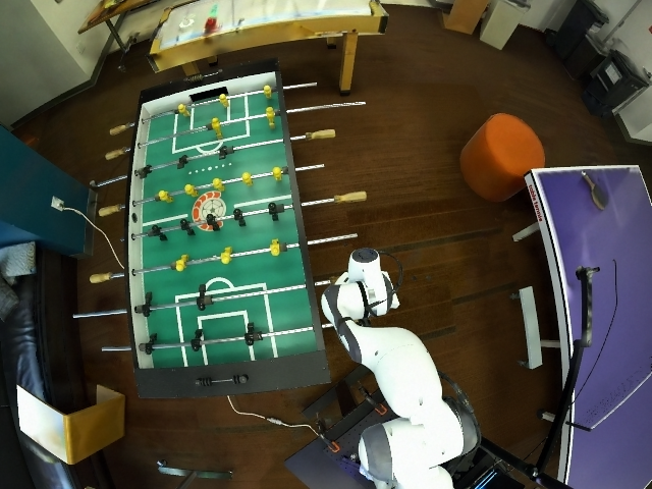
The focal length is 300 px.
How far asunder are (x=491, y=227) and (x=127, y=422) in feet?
10.031

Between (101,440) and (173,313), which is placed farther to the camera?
(101,440)

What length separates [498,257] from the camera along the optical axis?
1916 mm

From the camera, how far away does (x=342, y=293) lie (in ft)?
2.341

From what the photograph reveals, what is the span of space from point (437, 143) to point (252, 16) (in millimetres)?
1629

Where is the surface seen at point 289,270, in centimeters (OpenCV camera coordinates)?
(-13.7, 9.8, 111.0)

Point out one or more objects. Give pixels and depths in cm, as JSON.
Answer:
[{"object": "side table", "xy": [40, 421], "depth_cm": 93.0}]

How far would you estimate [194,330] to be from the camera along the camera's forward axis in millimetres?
1040

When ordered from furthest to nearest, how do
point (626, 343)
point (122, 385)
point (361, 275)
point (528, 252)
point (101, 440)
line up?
1. point (528, 252)
2. point (122, 385)
3. point (101, 440)
4. point (626, 343)
5. point (361, 275)

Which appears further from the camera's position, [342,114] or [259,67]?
[342,114]

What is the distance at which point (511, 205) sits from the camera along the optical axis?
6.623 ft

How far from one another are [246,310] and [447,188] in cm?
166.2

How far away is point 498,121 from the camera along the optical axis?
1688 mm

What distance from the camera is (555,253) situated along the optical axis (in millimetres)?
1167

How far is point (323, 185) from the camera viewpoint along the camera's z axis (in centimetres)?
199.1

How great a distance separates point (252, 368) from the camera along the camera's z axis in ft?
2.993

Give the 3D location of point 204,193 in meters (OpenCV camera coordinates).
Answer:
(-0.516, -0.218, 1.171)

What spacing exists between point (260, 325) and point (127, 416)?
1.599 meters
